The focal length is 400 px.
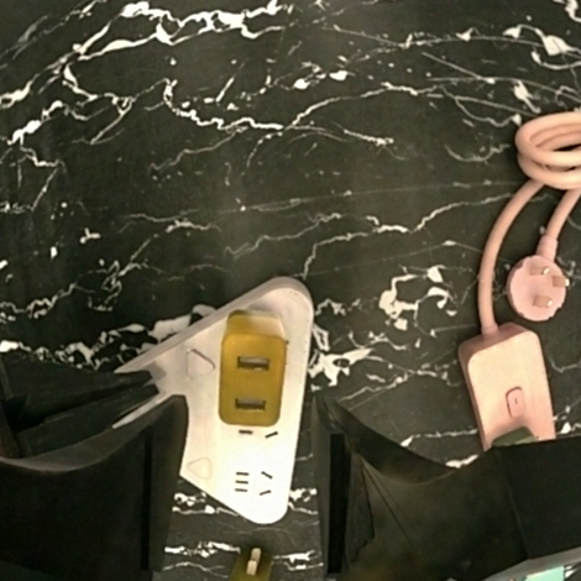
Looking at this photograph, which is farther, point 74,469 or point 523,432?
point 523,432

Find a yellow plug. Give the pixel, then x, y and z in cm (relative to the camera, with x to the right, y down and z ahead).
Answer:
(242,381), at (-1.9, 3.6, 15.5)

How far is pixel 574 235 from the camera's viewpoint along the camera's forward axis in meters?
0.200

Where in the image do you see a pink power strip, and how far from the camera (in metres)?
(509, 381), 0.192 metres

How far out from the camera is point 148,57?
216 mm

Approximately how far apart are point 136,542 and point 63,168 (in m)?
0.241

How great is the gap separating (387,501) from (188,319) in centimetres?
19.6

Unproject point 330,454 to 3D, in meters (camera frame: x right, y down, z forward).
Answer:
(0.011, 0.043, 0.099)

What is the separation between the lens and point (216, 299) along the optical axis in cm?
23.6

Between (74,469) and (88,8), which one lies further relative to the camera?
(88,8)

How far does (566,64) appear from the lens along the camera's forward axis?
183 mm

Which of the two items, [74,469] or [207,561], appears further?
[207,561]

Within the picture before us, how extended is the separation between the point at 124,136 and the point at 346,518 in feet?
0.786

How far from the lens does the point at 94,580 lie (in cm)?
6.1

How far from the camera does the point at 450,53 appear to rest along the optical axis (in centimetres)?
19.4

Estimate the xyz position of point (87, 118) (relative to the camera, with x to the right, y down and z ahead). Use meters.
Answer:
(-0.134, -0.118, 0.227)

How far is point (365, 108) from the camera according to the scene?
0.207 meters

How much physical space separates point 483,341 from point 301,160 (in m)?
0.143

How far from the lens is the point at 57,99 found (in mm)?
228
